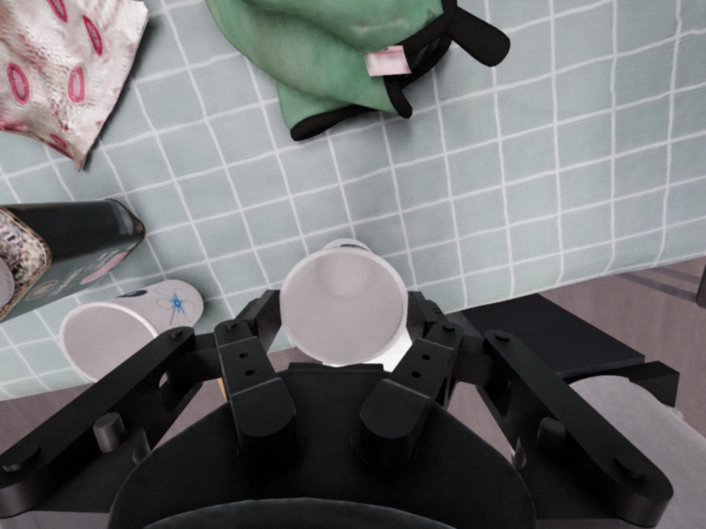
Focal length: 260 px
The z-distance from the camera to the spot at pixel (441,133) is 229 mm.
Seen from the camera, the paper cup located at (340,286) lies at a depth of 226 mm.
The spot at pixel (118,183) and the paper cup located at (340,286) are 220 mm apart.
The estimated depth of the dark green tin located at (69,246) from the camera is 183 mm.
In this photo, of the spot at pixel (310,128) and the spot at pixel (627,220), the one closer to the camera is the spot at pixel (310,128).
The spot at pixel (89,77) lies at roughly 207 mm from the camera.
